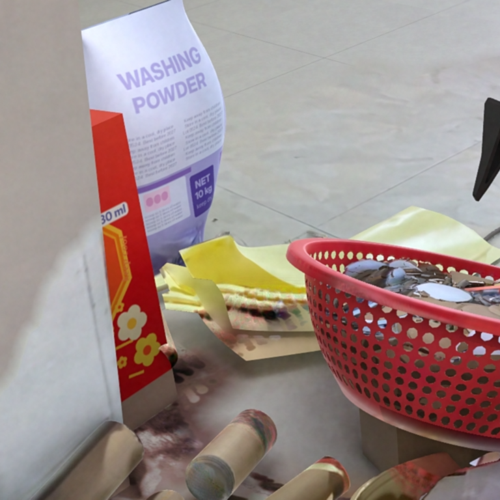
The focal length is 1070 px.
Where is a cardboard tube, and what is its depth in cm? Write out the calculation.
Location: (80, 481)
Edge pixels: (71, 455), (111, 494)
Size in pixels = √((111 - 71)² + (494 - 455)²) = 56 px
Actual size ≈ 6.1 cm
Distance from the camera = focal length × actual size / size in pixels = 1070 × 6.1 / 56 = 116.6 cm
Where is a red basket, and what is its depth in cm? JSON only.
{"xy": [302, 246], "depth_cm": 124.0}
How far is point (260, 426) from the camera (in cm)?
122.8
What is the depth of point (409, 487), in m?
1.167
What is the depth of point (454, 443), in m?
1.132
